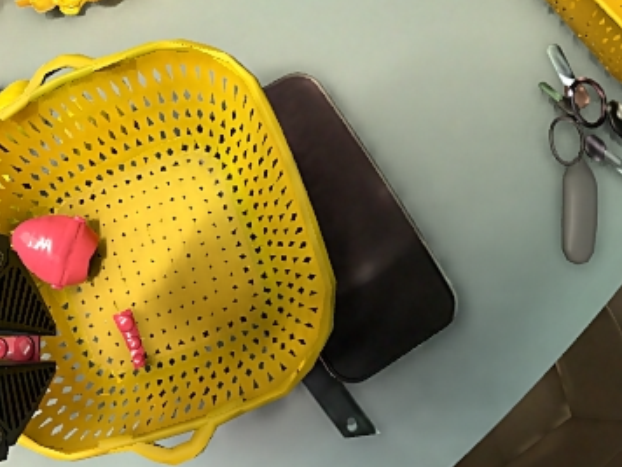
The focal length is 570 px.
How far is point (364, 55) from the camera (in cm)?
31.5
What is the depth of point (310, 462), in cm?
30.2
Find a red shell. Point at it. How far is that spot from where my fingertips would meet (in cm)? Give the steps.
Where the fingertips would meet: pixel (22, 348), depth ≈ 20.4 cm
Red shell: pixel (55, 250), depth ≈ 28.3 cm
Forward = object depth − fingertip depth = 28.3 − 20.4 = 7.9 cm
Right of the fingertips ≈ -1.2 cm
Down from the fingertips ≈ -4.4 cm
Straight-line distance = √(forward² + right² + down²) = √(7.9² + (-1.2)² + (-4.4)²) = 9.1 cm
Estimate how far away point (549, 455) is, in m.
0.913
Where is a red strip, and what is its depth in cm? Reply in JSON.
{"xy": [14, 347], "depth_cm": 20.1}
